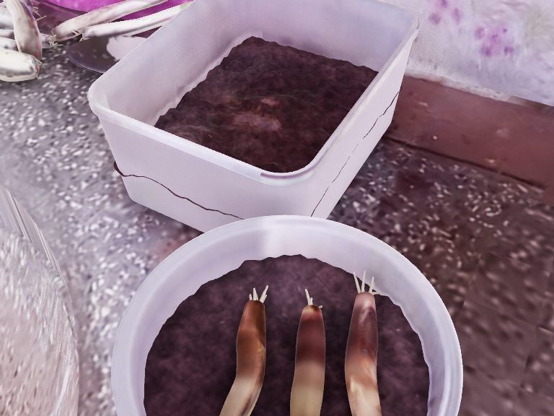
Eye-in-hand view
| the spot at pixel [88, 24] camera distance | 15.1 inches |
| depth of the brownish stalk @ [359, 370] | 7.4 inches |
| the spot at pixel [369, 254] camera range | 8.4 inches |
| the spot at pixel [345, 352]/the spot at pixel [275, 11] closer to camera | the spot at pixel [345, 352] |
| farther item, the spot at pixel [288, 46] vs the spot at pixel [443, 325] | the spot at pixel [288, 46] |
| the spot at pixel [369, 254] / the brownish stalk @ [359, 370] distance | 1.7 inches |
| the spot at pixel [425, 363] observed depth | 7.9 inches |
